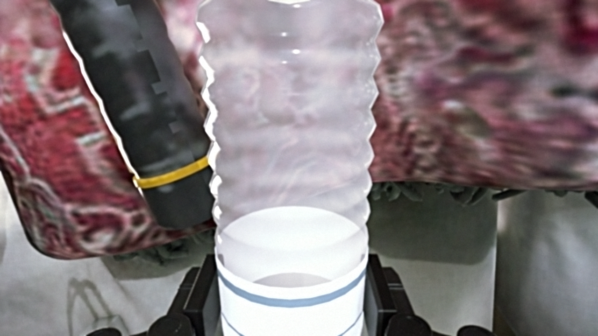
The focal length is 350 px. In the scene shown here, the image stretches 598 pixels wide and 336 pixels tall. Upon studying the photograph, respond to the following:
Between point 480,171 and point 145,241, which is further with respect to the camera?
point 145,241

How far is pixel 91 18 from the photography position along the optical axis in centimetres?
14.8

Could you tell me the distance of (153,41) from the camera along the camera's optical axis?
0.162 m

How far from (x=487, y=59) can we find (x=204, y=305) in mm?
141

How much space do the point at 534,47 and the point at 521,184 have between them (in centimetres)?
5.5

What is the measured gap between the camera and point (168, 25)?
18.7 centimetres

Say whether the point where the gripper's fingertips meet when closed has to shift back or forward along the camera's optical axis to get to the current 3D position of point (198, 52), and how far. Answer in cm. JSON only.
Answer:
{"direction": "forward", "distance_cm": 3.2}

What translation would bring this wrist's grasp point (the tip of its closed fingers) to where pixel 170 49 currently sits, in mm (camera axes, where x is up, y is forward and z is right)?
(101, 14, -60)

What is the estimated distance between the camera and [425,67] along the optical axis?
16.2 centimetres

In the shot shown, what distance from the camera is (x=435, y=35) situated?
0.151 meters

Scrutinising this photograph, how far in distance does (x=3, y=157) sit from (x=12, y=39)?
64 mm

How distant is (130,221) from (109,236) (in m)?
0.014

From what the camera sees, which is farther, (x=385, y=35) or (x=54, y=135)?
(x=54, y=135)

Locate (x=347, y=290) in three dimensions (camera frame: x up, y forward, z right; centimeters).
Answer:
(-4.4, 12.5, 1.7)

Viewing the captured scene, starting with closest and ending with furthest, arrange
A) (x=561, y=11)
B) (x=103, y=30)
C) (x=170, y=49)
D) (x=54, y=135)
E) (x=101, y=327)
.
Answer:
(x=561, y=11) < (x=103, y=30) < (x=170, y=49) < (x=54, y=135) < (x=101, y=327)

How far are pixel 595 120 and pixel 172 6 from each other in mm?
192

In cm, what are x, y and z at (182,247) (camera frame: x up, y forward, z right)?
(-7.0, 30.7, -10.2)

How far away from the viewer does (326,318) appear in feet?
0.406

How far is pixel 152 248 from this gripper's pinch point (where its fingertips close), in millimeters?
179

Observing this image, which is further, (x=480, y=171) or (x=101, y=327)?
(x=101, y=327)

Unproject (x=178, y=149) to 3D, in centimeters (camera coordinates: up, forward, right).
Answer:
(0.9, 17.1, -5.9)

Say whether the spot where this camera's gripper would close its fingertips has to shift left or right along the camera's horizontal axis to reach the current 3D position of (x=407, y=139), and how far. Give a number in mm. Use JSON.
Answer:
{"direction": "right", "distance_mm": 60}

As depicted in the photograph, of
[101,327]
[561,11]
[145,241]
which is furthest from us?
[101,327]

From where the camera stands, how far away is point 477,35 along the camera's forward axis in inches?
5.46

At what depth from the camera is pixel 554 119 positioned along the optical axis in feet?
0.427

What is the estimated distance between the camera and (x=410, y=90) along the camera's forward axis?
172 millimetres

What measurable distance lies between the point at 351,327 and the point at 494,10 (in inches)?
5.15
